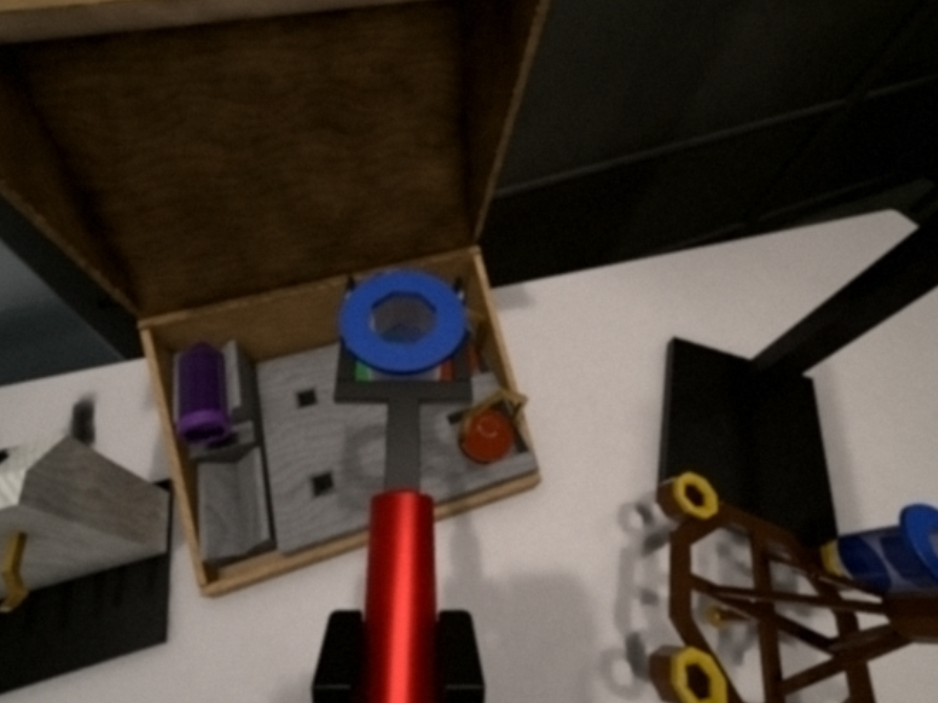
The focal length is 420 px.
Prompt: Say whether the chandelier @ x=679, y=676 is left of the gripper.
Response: no

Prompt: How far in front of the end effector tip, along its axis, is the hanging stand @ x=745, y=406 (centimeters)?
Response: 23.6

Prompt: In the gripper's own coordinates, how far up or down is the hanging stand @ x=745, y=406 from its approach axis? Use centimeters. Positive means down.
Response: +4.2

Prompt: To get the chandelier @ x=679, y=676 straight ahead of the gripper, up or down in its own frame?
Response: down

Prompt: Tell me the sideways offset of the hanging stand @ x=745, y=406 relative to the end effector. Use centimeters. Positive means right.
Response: +26.8

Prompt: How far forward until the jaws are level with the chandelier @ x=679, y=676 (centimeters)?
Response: 7.1

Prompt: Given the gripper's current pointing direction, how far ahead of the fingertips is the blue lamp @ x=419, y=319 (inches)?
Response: 3.4

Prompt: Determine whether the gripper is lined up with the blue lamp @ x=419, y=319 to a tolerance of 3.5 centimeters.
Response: no

